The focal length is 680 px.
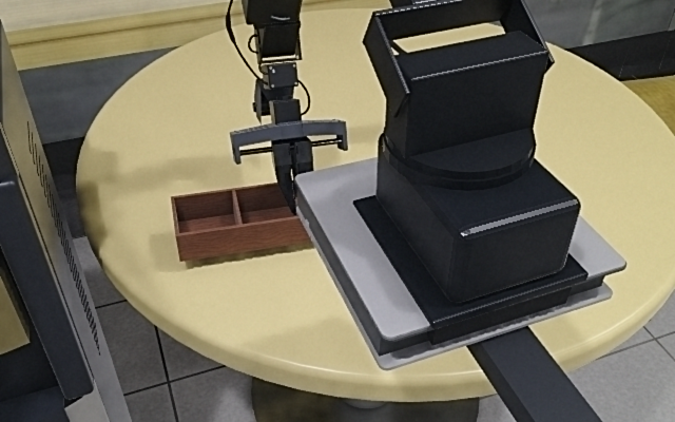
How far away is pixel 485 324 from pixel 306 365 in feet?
1.17

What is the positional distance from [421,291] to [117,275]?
1.827 ft

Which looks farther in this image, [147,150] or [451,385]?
[147,150]

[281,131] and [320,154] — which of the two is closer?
[281,131]

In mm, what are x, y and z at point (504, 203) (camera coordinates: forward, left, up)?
(417, -103, 5)

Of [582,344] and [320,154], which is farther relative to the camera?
[320,154]

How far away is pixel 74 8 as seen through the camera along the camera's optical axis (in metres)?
1.48

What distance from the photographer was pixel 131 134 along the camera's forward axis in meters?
1.12

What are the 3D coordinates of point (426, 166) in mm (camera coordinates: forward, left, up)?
(427, -56, 28)

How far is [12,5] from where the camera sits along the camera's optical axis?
4.868 ft

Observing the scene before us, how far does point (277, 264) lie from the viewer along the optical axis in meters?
0.90

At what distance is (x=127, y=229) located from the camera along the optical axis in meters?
0.94

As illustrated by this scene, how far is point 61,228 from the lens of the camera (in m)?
1.01

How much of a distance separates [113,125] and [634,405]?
131.6 cm

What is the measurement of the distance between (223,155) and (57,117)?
3.752ft

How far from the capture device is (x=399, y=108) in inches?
16.35

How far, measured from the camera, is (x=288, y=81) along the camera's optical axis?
0.85 meters
